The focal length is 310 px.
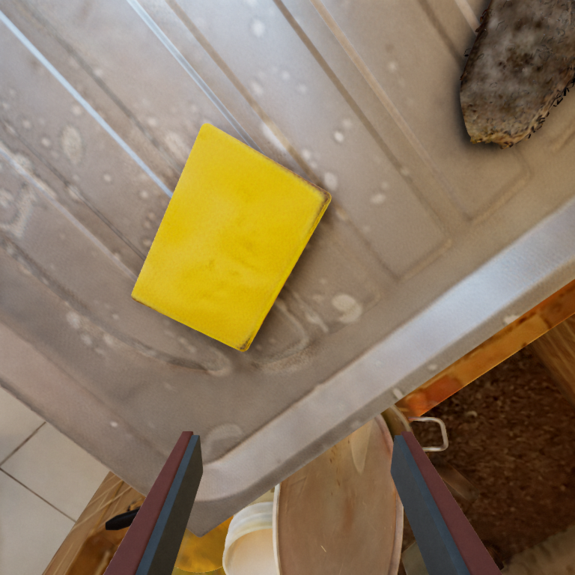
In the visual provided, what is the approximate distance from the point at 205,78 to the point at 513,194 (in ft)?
0.60

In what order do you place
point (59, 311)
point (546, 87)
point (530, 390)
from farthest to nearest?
point (530, 390) > point (59, 311) > point (546, 87)

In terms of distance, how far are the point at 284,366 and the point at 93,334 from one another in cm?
12.8

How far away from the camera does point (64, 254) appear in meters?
0.19

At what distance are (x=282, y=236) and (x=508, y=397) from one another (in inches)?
54.51

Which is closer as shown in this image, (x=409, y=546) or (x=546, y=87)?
(x=546, y=87)

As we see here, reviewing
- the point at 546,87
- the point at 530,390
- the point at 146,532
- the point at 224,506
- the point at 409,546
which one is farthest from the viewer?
the point at 409,546

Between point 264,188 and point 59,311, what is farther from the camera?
point 59,311

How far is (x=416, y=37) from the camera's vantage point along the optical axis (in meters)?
0.15

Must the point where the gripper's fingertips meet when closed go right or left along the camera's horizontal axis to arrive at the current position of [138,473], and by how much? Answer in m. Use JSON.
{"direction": "left", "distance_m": 0.114}

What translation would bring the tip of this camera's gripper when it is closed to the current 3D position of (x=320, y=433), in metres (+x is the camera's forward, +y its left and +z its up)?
(0.074, -0.019, -0.037)

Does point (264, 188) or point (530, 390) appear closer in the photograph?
point (264, 188)

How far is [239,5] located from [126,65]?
65 mm

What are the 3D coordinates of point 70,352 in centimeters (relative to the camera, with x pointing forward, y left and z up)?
(20.5, 14.6, -4.4)

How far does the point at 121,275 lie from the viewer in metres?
0.19

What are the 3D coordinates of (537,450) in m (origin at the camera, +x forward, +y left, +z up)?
(1.227, -1.006, -0.654)

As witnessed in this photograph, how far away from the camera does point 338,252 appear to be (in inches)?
7.29

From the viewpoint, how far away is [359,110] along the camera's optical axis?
16.5 cm

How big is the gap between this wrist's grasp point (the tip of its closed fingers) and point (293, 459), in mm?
99

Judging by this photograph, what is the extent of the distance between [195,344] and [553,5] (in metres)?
0.25

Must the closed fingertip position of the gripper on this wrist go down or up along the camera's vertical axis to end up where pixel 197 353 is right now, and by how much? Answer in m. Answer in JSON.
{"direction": "up", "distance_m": 0.021}

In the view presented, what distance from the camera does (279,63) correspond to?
0.518 feet

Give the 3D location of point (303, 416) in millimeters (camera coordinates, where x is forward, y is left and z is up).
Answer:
(215, -11, -91)

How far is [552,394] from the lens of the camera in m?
1.16

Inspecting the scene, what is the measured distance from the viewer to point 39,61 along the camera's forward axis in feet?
0.52

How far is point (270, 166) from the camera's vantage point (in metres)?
0.15

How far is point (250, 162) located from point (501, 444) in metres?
1.54
